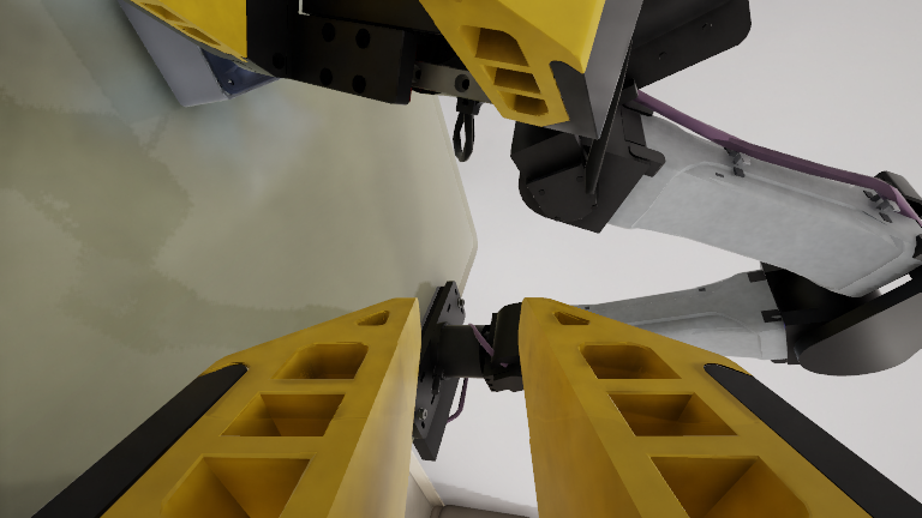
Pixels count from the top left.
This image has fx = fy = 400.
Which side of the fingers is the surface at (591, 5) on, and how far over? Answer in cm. Probably 1.8 cm to the right.
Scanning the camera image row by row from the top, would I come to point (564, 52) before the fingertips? Yes.
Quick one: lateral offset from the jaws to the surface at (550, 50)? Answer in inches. Approximately 0.5 in to the right.
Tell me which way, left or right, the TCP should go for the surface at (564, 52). Right, that's it.
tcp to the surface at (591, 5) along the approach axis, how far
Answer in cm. Roughly 1.1 cm ahead of the tips.
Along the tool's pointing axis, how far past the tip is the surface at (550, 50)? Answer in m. The surface at (550, 50): 0.011 m.
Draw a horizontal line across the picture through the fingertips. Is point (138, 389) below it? Yes.
